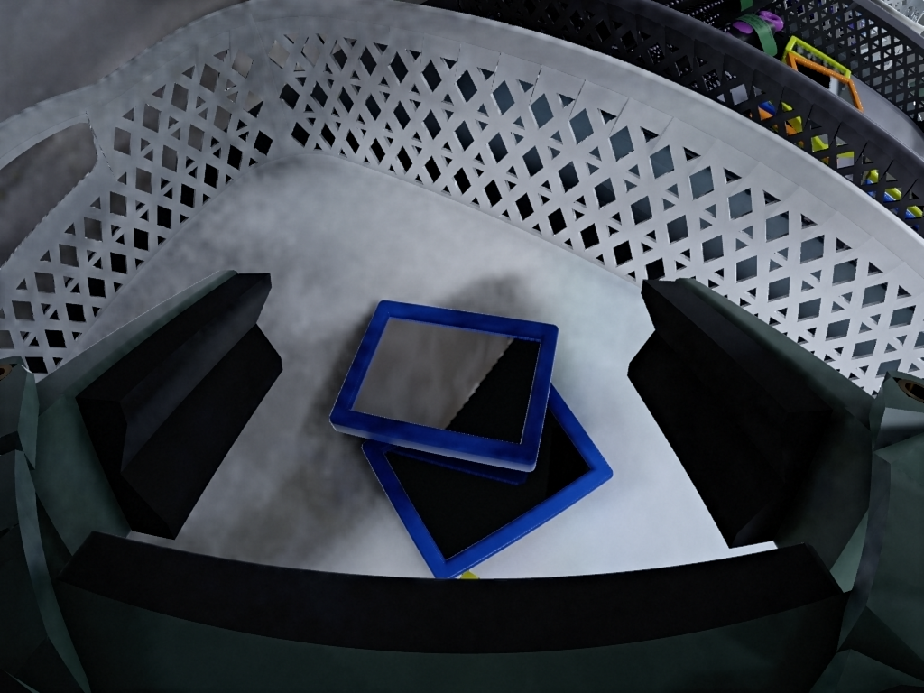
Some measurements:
- tool tip to the small blue mirror seen at (x=408, y=369) along axis: 1.5 cm
- horizontal and vertical fingertip correction for the point at (x=383, y=115): Left by 2.5 cm, up by 4.5 cm
- approach-axis distance from fingertips to the point at (x=368, y=18): 5.5 cm
- L/R offset from the gripper to the small blue mirror seen at (x=408, y=369): Left by 1.3 cm
- the small blue mirror seen at (x=408, y=369) up/down offset (gripper frame): Down by 2.3 cm
- the point at (x=368, y=18) vert. offset from the gripper axis, wrist cam: Up by 7.6 cm
